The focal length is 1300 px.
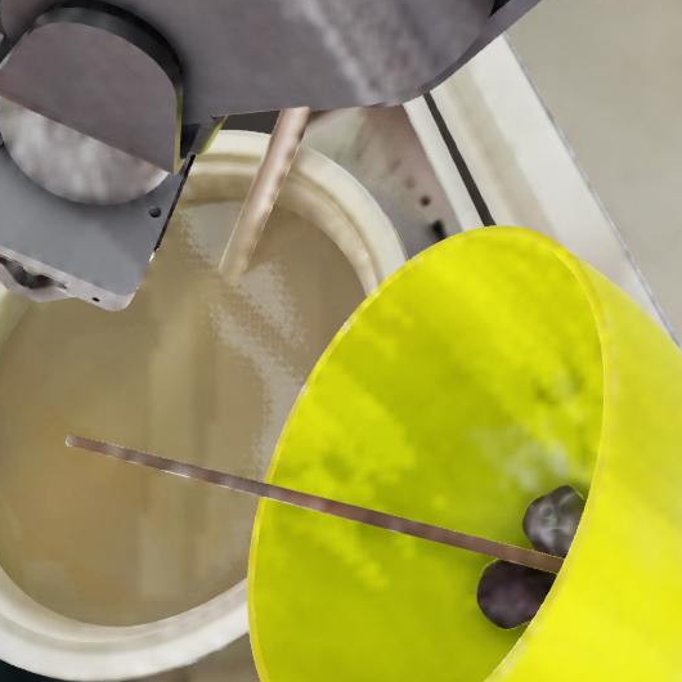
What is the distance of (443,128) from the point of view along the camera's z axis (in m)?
0.738

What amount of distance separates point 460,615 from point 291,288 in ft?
0.962

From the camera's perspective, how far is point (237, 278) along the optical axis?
85.2cm

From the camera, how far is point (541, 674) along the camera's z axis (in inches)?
16.48

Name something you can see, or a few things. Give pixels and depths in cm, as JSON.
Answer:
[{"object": "brown chopstick", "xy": [238, 483], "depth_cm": 57.5}, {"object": "long utensil handle", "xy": [269, 175], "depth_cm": 83.0}]

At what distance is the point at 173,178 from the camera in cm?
40.7

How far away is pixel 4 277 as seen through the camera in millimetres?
466

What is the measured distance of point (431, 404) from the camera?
609mm

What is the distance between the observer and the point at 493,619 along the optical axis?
589 millimetres

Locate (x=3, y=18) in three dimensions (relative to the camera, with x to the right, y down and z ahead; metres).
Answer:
(-0.084, -0.080, 0.321)

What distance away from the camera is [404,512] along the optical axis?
0.612 meters

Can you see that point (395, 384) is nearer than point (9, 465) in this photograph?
Yes

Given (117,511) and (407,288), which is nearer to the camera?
(407,288)

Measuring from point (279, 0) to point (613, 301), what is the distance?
21.0 cm

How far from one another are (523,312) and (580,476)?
0.089 meters

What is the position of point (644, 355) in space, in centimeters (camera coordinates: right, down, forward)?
(10.4, 0.5, 44.6)

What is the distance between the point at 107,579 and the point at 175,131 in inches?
20.31

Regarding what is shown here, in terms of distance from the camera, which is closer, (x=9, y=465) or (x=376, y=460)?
(x=376, y=460)
